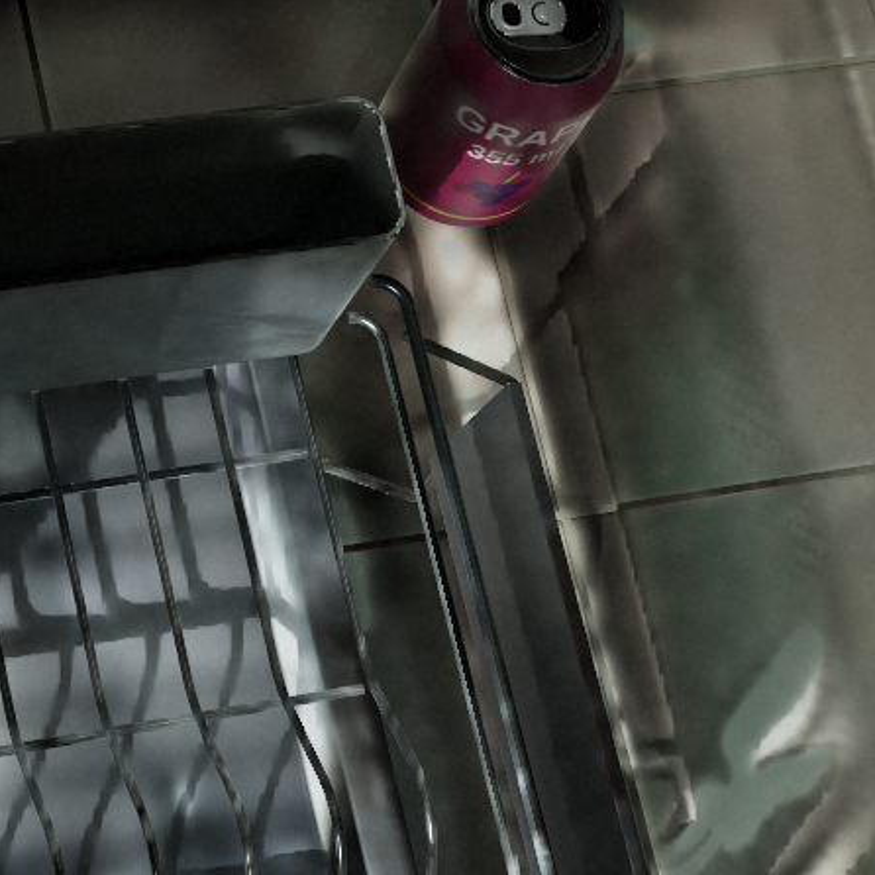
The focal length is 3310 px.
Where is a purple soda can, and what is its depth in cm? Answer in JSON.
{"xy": [520, 48], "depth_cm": 110.8}
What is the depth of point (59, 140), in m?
1.022
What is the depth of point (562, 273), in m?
1.212
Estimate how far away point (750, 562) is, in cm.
118.5
